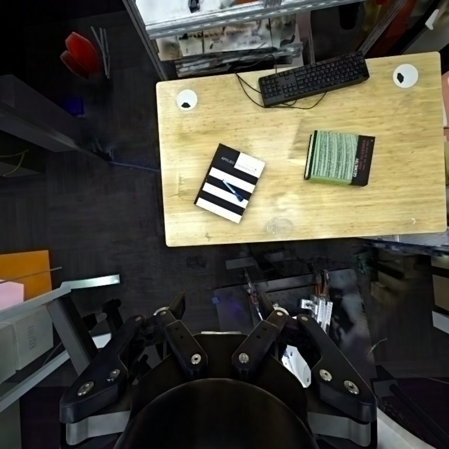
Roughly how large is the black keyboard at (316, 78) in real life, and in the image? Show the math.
Physical size: about 43.7 cm
Edge pixels: (261, 93), (366, 65)
Size in the image = sqrt((366 - 261)^2 + (93 - 65)^2) = 109 px
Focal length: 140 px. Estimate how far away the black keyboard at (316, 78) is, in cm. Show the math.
Distance from the camera = focal length * physical size / size in the image = 140 * 43.7 / 109 = 56.1 cm
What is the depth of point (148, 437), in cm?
3.6
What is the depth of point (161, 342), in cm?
11.2
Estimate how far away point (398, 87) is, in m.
0.58
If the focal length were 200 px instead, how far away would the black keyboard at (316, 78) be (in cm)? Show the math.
Distance from the camera = focal length * physical size / size in the image = 200 * 43.7 / 109 = 80.2 cm
